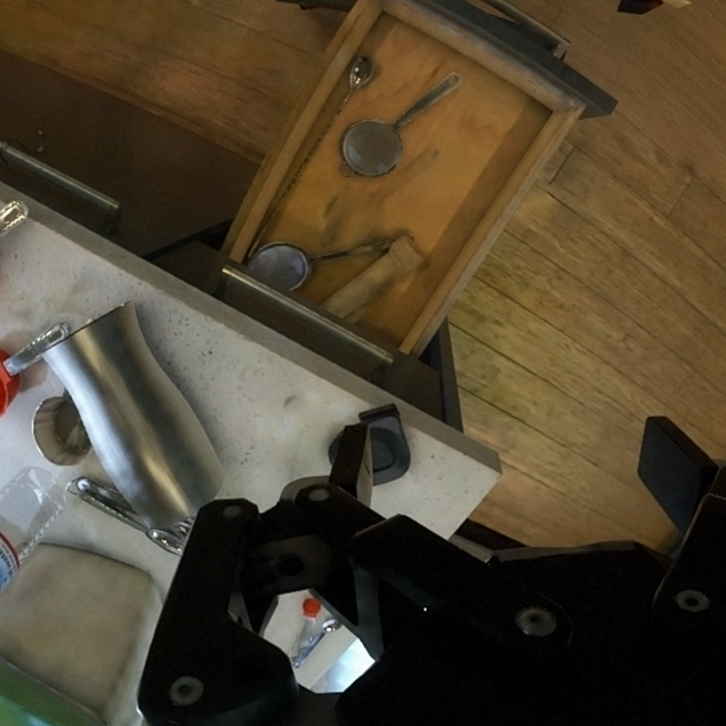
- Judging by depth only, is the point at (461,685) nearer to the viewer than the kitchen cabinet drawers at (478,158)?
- yes
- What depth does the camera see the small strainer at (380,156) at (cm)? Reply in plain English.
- The distance between the lens and the small strainer at (380,156) is 59.1 cm.
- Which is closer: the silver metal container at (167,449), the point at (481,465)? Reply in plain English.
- Weighing the silver metal container at (167,449) against the point at (481,465) for camera distance, the nearer is the silver metal container at (167,449).
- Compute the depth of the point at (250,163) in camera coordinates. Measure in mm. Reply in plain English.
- The depth of the point at (250,163) is 1074 mm.
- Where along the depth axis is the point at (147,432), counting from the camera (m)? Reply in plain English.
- From the viewpoint of this photo, the point at (147,432) is 0.348 m away.
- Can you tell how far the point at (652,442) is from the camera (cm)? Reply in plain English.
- The camera is separated from the point at (652,442) by 14.0 cm.
